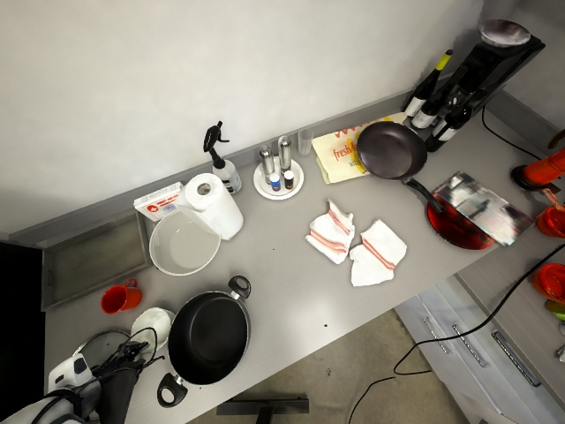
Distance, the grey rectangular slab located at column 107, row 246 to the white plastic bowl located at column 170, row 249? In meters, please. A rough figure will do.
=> ~0.27m
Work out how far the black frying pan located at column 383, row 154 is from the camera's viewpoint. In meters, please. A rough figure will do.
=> ~0.93m
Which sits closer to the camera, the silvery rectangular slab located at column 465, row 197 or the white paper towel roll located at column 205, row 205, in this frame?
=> The white paper towel roll
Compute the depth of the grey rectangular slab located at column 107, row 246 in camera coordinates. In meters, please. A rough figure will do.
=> ~0.81m
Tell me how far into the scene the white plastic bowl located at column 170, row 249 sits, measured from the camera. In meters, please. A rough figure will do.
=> ~0.80m
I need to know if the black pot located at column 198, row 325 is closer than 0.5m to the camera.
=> No
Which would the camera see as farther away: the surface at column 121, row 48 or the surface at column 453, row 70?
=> The surface at column 453, row 70
